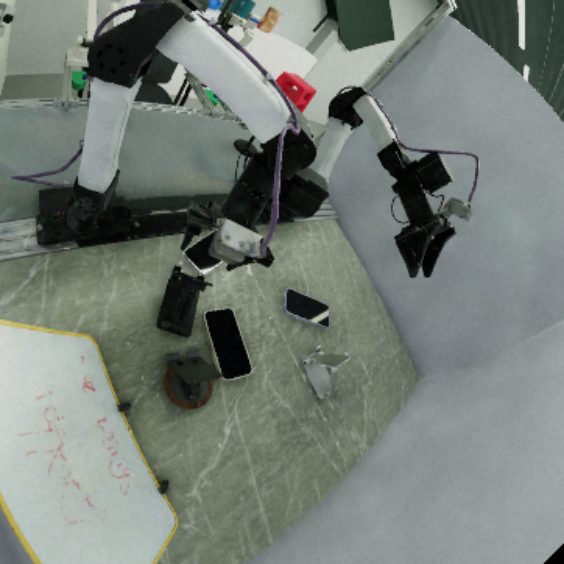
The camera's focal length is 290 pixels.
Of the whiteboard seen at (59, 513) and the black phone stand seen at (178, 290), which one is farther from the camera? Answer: The black phone stand
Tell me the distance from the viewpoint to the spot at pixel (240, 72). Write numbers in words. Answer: Two hundred fifty-three millimetres
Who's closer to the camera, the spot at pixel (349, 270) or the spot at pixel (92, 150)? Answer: The spot at pixel (92, 150)
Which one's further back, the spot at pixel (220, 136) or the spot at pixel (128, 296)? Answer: The spot at pixel (220, 136)
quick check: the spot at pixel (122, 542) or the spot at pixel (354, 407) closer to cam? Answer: The spot at pixel (122, 542)
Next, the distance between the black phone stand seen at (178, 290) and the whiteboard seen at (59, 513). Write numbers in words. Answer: Four hundred fifty-nine millimetres
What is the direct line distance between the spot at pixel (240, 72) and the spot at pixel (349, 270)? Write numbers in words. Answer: Eight hundred four millimetres
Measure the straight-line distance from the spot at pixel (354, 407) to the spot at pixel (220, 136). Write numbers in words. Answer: Nine hundred seventy-nine millimetres
